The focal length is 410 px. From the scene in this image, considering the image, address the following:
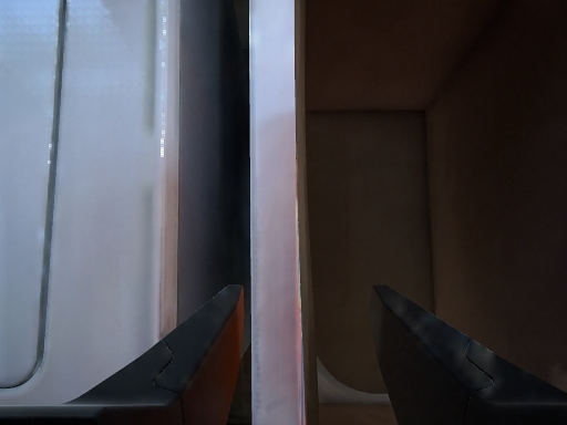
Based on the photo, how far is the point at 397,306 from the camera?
98 millimetres

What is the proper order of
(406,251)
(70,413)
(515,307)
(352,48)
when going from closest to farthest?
(70,413)
(515,307)
(352,48)
(406,251)

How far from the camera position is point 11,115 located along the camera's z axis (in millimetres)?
318

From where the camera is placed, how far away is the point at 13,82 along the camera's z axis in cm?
32.3

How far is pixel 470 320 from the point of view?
0.761ft

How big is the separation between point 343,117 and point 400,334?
24.7cm

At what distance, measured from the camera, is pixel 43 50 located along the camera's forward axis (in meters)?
0.327

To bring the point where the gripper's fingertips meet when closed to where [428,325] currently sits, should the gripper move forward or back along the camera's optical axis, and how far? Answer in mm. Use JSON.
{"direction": "back", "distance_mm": 29}

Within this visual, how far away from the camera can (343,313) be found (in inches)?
11.48

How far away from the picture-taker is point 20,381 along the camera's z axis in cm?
28.7

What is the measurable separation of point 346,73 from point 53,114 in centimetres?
22.7

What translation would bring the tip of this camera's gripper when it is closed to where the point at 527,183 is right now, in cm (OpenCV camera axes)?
(9.9, -3.8, 6.1)

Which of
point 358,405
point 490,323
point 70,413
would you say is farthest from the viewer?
point 358,405

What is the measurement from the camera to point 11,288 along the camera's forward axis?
0.297m

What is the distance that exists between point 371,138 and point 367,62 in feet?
0.243

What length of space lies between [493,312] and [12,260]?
0.318 meters

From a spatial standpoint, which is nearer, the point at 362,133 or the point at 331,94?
the point at 331,94

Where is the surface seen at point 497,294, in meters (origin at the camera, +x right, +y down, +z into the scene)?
(0.106, 0.041, 0.203)

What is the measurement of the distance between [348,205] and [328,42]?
0.119m

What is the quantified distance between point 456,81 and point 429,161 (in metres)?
0.067

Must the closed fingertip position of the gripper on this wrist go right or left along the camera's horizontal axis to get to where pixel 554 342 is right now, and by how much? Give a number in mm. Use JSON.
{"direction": "right", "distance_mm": 99}

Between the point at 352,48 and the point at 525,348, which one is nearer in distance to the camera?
the point at 525,348

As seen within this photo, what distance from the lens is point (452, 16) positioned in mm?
204

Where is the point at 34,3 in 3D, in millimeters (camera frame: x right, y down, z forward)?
(-203, -170, 334)

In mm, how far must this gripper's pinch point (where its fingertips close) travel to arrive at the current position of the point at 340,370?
192

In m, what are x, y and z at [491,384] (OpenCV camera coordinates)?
(0.034, 0.028, 0.066)

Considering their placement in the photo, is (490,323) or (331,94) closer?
(490,323)
